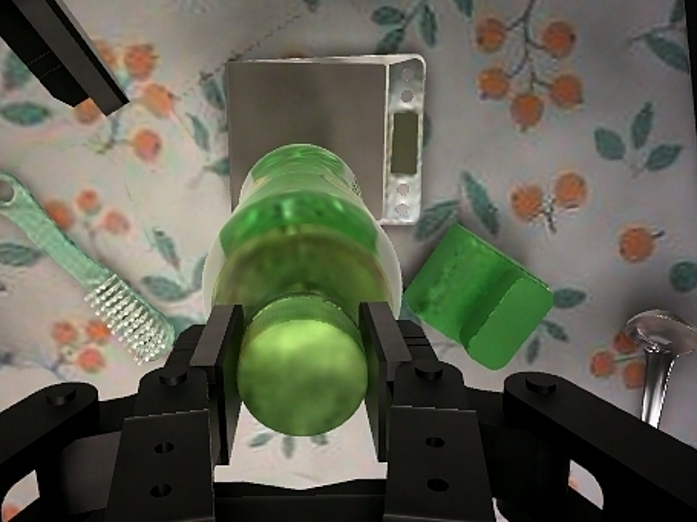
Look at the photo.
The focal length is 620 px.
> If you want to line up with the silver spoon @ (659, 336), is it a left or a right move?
Right
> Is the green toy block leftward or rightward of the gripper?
Right
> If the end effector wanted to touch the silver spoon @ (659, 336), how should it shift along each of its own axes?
246mm right, then 106mm down, then 256mm forward
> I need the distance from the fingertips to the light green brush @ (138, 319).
288mm
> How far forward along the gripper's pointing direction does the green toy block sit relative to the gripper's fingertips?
227mm
